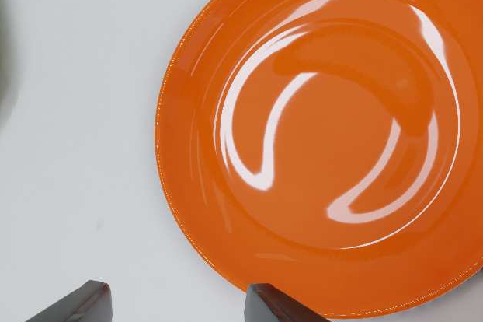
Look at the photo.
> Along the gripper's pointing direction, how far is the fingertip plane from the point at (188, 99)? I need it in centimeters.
Roughly 13.5 centimeters
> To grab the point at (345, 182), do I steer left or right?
Right
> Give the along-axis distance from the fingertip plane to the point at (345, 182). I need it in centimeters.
Roughly 8.9 centimeters
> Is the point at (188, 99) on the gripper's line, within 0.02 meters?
No
